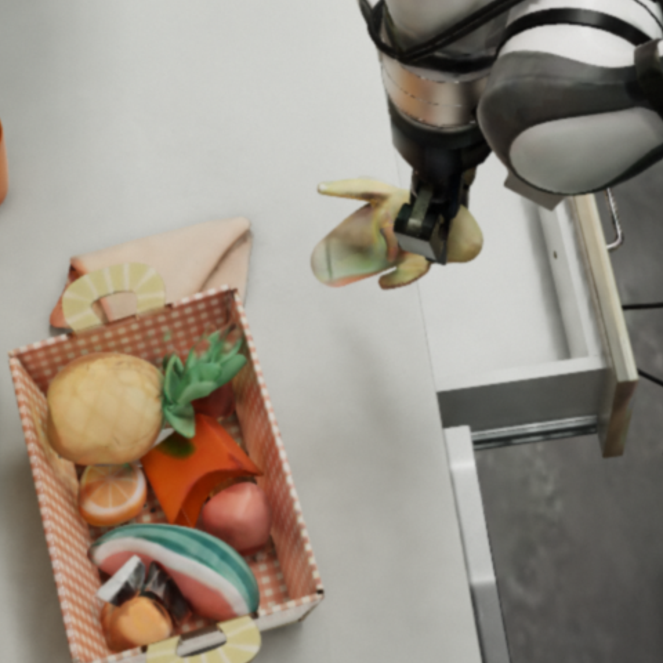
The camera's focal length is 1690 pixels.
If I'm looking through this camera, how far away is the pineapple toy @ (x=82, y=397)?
1.26 m.
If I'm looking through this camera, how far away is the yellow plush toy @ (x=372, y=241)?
1.24 m.
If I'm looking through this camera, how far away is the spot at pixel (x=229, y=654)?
1.16 m.
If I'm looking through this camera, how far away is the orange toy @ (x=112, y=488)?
1.30 m.
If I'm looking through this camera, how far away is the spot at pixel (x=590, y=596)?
2.20 m.
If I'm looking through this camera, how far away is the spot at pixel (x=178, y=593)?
1.25 m.
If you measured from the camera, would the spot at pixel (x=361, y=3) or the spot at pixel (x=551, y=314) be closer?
The spot at pixel (x=361, y=3).
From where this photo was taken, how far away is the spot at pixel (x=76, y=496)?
1.32 m.
